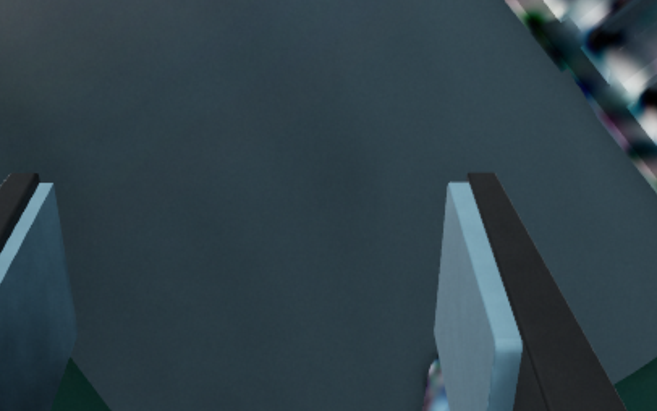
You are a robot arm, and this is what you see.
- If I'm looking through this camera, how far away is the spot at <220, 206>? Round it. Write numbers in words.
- Twenty-one centimetres
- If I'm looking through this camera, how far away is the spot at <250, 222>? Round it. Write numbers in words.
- Twenty-one centimetres
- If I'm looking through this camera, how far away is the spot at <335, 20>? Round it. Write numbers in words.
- Twenty centimetres
